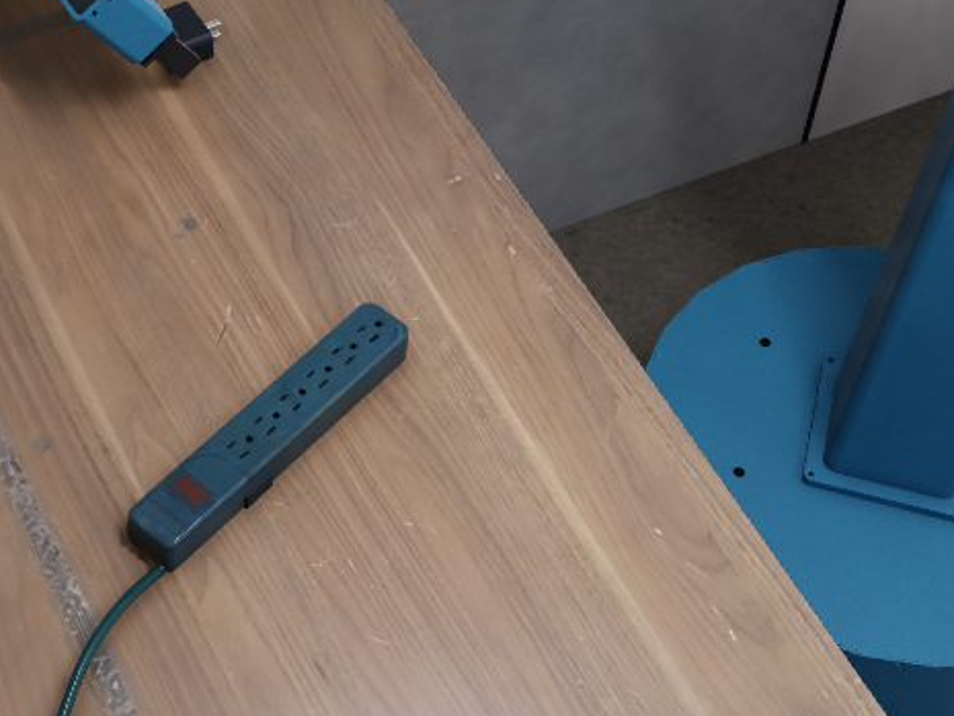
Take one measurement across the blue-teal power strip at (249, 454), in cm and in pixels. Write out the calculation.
Physical span ≈ 26.8 cm
Endpoints: (139, 551), (399, 322)
Span in pixels = √((399 − 139)² + (551 − 322)²) = 346 px
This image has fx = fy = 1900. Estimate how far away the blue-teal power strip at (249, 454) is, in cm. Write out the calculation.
Depth = focal length × physical span / span in pixels = 1900 × 26.8 / 346 = 147.2 cm
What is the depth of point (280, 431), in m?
1.378
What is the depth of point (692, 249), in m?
2.634
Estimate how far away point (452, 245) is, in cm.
152.3
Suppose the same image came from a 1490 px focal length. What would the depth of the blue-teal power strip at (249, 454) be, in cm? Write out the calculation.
Depth = focal length × physical span / span in pixels = 1490 × 26.8 / 346 = 115.4 cm
